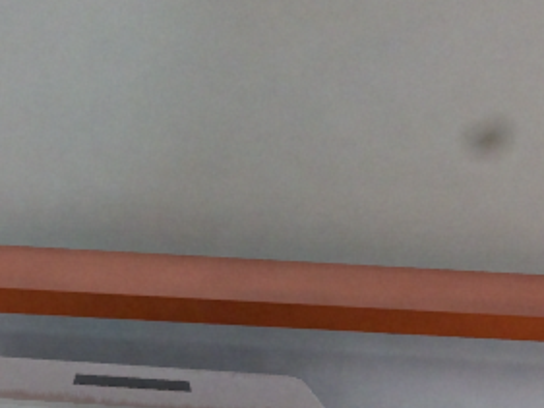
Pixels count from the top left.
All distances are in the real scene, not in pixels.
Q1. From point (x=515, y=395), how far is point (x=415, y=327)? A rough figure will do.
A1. 0.06 m

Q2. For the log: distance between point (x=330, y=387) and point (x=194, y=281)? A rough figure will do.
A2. 0.04 m

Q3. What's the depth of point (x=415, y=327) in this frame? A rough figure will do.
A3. 0.09 m

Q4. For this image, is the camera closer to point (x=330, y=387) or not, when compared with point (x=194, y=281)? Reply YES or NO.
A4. NO

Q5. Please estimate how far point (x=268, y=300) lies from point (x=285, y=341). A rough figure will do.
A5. 0.05 m

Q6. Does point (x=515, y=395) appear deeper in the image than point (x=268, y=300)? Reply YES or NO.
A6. YES

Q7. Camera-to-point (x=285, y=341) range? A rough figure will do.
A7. 0.14 m

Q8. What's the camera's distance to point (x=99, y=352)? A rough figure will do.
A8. 0.14 m

